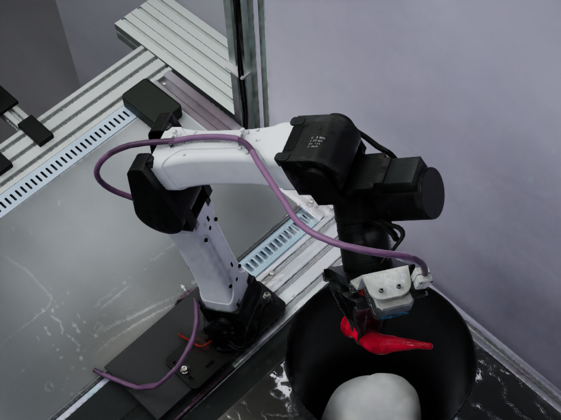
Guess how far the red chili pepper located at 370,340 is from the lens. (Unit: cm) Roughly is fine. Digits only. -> 114
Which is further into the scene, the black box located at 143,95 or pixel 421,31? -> black box located at 143,95
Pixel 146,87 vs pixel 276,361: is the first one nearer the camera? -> no
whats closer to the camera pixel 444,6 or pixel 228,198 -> pixel 444,6
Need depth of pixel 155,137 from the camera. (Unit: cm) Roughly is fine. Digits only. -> 120
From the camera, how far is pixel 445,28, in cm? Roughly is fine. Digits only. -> 119
